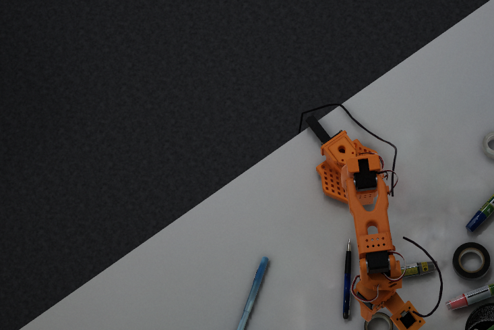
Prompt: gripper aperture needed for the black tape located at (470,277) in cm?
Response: Approx. 6 cm

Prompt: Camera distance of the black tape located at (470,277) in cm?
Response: Approx. 294 cm

